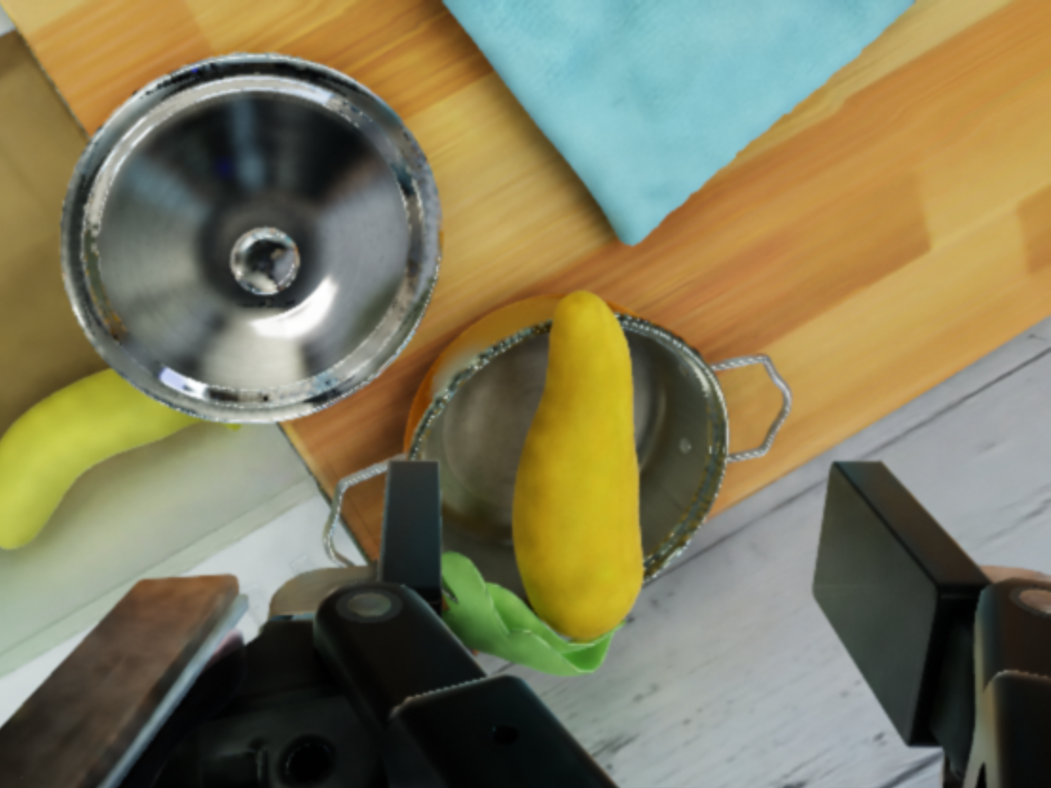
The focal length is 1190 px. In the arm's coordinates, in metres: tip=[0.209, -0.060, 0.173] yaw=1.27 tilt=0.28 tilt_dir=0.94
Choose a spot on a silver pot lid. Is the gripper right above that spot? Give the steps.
Silver pot lid: pixel (276, 249)
Going straight down, the gripper lands at: (362, 191)
Offset right in the picture: about -0.025 m
Offset up in the picture: about -0.010 m
Picture right, in the arm's axes = (cos(yaw), sin(yaw)) = (cos(1.27), sin(1.27)) = (0.296, 0.955)
Picture up, in the arm's axes = (-sin(yaw), cos(yaw)) = (-0.955, 0.296)
Move = offset right * picture right + offset up * picture up = -0.025 * (0.296, 0.955) + (-0.010) * (-0.955, 0.296) = (0.002, -0.027) m
Target = tip + move = (0.209, -0.060) + (0.002, -0.027) = (0.211, -0.087) m
Distance to move = sqrt(0.002^2 + (-0.027)^2) = 0.027 m
Lined up (within 0.02 m)? 0.027 >= 0.02, so no
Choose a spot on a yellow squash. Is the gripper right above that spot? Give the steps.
Yellow squash: pixel (564, 464)
Going straight down, the gripper lands at: (362, 191)
Offset right in the picture: about 0.042 m
Offset up in the picture: about -0.064 m
Picture right, in the arm's axes = (cos(yaw), sin(yaw)) = (cos(1.27), sin(1.27)) = (0.296, 0.955)
Picture up, in the arm's axes = (-sin(yaw), cos(yaw)) = (-0.955, 0.296)
Move = offset right * picture right + offset up * picture up = 0.042 * (0.296, 0.955) + (-0.064) * (-0.955, 0.296) = (0.074, 0.021) m
Target = tip + move = (0.209, -0.060) + (0.074, 0.021) = (0.283, -0.039) m
Distance to move = sqrt(0.074^2 + 0.021^2) = 0.077 m
Lined up (within 0.02 m)? 0.077 >= 0.02, so no
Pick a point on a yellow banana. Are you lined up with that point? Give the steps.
Yellow banana: pixel (73, 443)
Going straight down, the gripper lands at: (362, 191)
Offset right in the picture: about -0.085 m
Offset up in the picture: about -0.098 m
Picture right, in the arm's axes = (cos(yaw), sin(yaw)) = (cos(1.27), sin(1.27)) = (0.296, 0.955)
Picture up, in the arm's axes = (-sin(yaw), cos(yaw)) = (-0.955, 0.296)
Move = offset right * picture right + offset up * picture up = -0.085 * (0.296, 0.955) + (-0.098) * (-0.955, 0.296) = (0.068, -0.110) m
Target = tip + move = (0.209, -0.060) + (0.068, -0.110) = (0.277, -0.170) m
Distance to move = sqrt(0.068^2 + (-0.110)^2) = 0.129 m
Lined up (within 0.02 m)? 0.129 >= 0.02, so no
